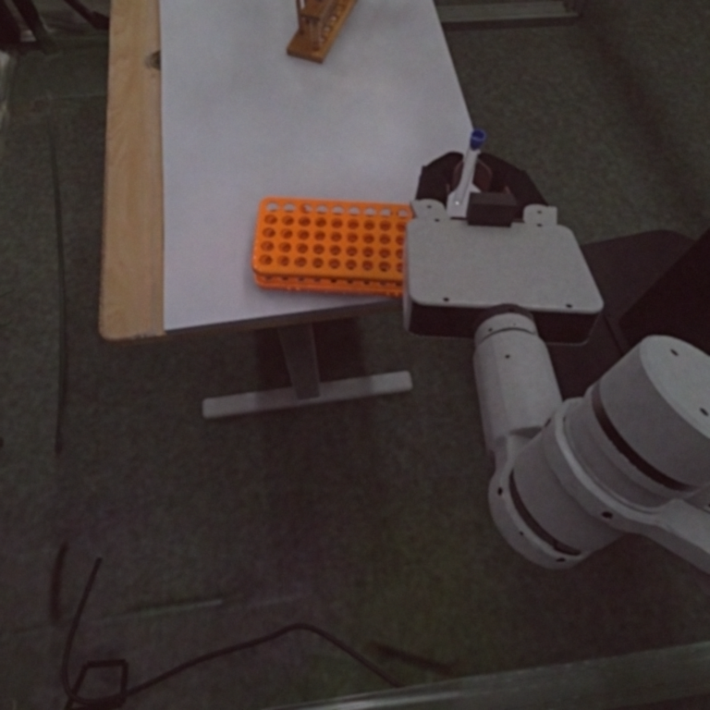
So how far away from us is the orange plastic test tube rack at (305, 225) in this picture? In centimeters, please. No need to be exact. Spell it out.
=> Seventy-eight centimetres
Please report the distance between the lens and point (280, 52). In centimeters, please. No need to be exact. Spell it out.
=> Ninety-three centimetres
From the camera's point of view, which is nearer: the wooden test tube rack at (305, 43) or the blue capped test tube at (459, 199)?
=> The blue capped test tube
